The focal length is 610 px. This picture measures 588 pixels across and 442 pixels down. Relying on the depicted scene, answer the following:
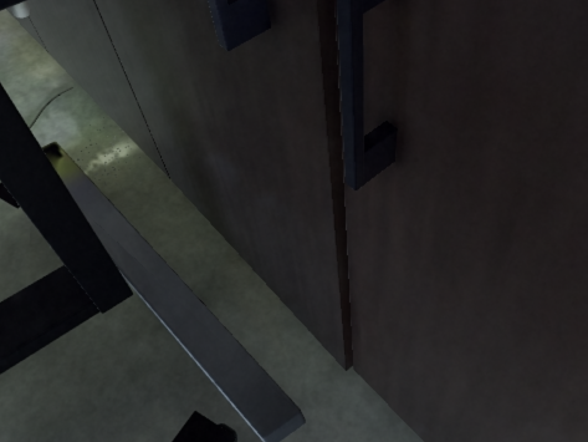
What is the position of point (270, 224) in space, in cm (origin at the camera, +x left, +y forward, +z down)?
(2.5, 66.1, 0.4)

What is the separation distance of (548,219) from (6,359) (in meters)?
0.717

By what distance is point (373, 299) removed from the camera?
0.559 m

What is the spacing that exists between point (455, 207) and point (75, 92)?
3.621 feet

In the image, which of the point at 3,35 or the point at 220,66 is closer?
the point at 220,66

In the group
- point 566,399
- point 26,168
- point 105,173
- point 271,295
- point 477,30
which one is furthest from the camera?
point 105,173

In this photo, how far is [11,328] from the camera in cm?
80.9

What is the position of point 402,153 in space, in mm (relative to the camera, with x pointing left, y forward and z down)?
(-66, 366, -41)

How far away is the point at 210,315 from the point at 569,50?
661 mm

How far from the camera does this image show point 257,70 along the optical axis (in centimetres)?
44.6

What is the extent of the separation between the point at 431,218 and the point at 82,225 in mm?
464

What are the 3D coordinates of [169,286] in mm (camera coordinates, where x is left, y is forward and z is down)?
(169, 849, 90)

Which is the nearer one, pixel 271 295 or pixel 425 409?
pixel 425 409

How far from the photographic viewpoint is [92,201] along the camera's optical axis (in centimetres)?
95.0

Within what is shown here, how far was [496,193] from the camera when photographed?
0.312 meters

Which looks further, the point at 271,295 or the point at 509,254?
the point at 271,295

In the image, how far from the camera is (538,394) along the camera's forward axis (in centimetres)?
40.6

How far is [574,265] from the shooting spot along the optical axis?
294 mm

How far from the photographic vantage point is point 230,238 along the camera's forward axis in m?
0.873

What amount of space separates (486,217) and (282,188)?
0.254 meters

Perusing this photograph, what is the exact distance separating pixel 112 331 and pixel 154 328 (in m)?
0.065

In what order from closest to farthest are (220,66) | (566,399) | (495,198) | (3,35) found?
(495,198) < (566,399) < (220,66) < (3,35)

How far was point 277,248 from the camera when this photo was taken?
69.3 cm
